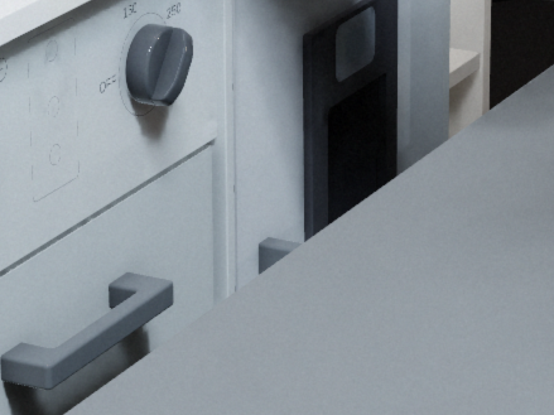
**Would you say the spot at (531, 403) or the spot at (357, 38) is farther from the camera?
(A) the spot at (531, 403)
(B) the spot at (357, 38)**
(B) the spot at (357, 38)

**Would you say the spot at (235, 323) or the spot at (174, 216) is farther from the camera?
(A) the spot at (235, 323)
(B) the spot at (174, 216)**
(B) the spot at (174, 216)

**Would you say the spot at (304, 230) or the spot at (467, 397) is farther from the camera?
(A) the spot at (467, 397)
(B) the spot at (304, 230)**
(B) the spot at (304, 230)

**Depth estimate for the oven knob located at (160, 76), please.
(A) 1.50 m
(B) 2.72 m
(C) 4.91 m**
(A) 1.50 m

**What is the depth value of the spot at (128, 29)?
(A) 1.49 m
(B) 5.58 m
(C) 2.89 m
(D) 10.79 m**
(A) 1.49 m

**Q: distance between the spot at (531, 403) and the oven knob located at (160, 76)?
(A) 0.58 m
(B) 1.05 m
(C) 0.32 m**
(C) 0.32 m

